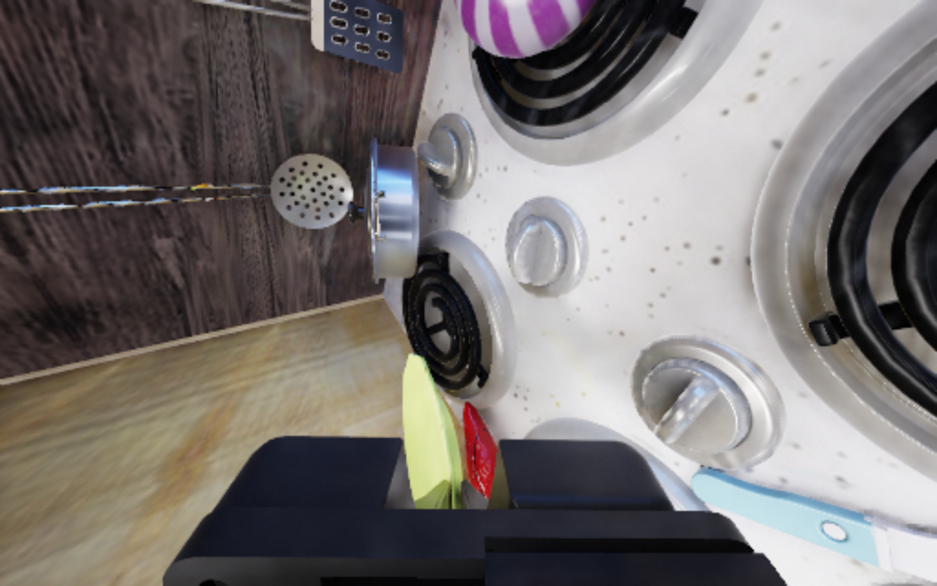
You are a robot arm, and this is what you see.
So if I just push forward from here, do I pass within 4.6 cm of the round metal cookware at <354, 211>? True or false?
false

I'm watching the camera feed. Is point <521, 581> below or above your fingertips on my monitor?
Point <521, 581> appears below the fingertips in the photo.

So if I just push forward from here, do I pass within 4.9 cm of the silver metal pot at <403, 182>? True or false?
false

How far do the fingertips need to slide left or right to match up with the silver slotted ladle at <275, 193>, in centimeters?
For the silver slotted ladle at <275, 193>: 11.3 cm to the left.

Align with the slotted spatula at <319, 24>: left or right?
I'd say left.

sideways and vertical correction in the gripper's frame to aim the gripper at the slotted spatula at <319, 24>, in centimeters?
To line the gripper up with the slotted spatula at <319, 24> in its own frame, it should move 6.7 cm to the left and 18.8 cm up.

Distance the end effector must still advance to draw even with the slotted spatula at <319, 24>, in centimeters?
About 11.0 cm along the axis.

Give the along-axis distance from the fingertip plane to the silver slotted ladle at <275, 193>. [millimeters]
About 124 mm.

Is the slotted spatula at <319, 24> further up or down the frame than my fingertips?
In the frame, the slotted spatula at <319, 24> appears further up.

